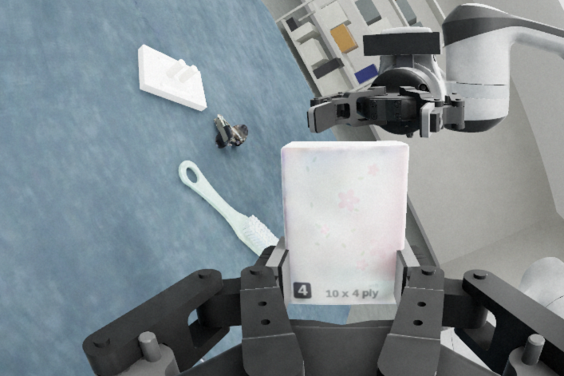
Question: In the approach direction, what's the distance between the fingertips and the white rectangular plate seen at x=175, y=87? Round it.
Answer: 20 cm.

Question: How much up-down offset separates the white rectangular plate seen at x=175, y=87 from the TCP's approach line in the tool frame? Round it.
Answer: Up 11 cm.

Question: how much to nudge the hand left or right for the white rectangular plate seen at x=175, y=87
Round it.
Answer: Left 19 cm.

